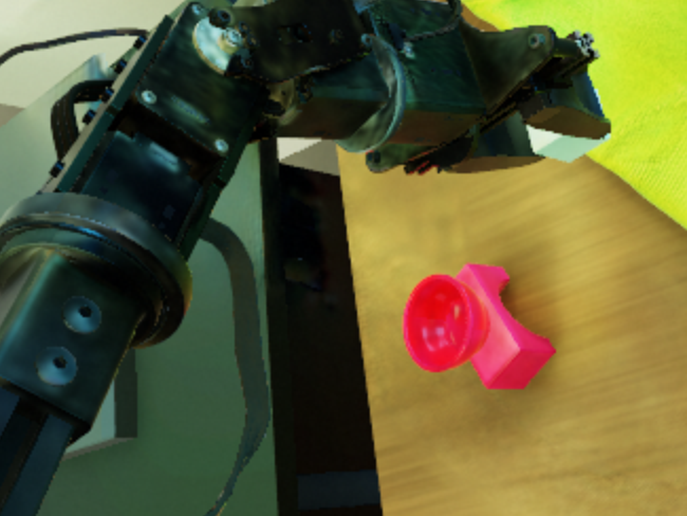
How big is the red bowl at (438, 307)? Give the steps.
Actual span ≈ 4.5 cm
Opposite edges: (447, 274), (447, 370)
Span in the image = 370 − 274 = 96 px
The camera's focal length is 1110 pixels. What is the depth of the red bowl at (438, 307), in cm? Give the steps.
Distance from the camera = focal length × actual span ÷ span in the image = 1110 × 4.5 ÷ 96 = 52.0 cm
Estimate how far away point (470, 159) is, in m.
0.423
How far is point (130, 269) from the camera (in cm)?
25.1
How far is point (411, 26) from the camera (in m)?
0.379
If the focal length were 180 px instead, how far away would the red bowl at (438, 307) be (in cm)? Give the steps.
Distance from the camera = focal length × actual span ÷ span in the image = 180 × 4.5 ÷ 96 = 8.4 cm
